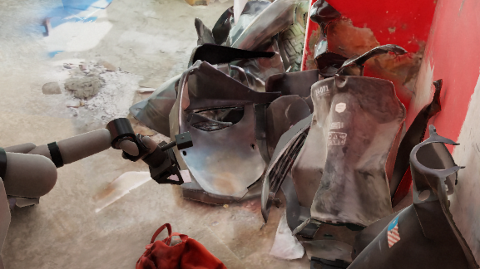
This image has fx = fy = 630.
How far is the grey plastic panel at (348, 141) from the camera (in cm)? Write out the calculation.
Real size ≈ 42.6 cm
Opposite edges: (336, 225), (358, 75)
Size in the image = √((358 − 336)² + (225 − 75)²) = 152 px
Depth = focal length × real size / size in the image = 630 × 42.6 / 152 = 176.6 cm
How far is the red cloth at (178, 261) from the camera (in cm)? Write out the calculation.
Real size ≈ 22.3 cm
Opposite edges: (137, 261), (221, 261)
Size in the image = 221 − 137 = 84 px
Depth = focal length × real size / size in the image = 630 × 22.3 / 84 = 167.2 cm
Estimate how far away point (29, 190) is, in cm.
120.3
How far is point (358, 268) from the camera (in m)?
1.53
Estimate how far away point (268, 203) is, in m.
1.88
